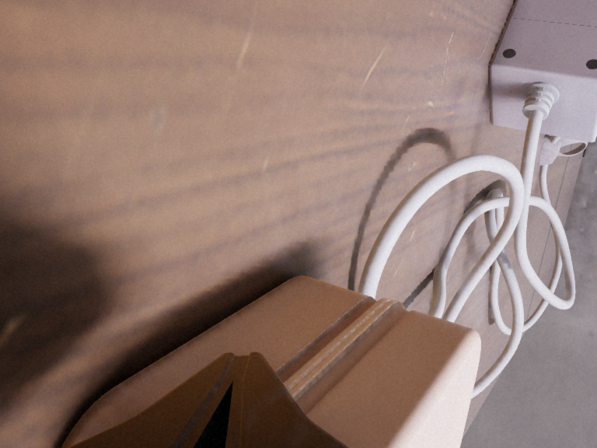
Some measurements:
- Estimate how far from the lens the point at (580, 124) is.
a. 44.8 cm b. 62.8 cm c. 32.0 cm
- c
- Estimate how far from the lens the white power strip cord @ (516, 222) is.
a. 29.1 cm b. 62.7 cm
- a
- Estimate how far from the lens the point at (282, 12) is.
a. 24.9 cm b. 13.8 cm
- b
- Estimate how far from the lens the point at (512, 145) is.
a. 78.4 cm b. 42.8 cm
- b
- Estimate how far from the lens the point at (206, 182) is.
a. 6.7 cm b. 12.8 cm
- b
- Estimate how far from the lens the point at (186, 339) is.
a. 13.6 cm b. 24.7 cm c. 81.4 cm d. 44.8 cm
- a
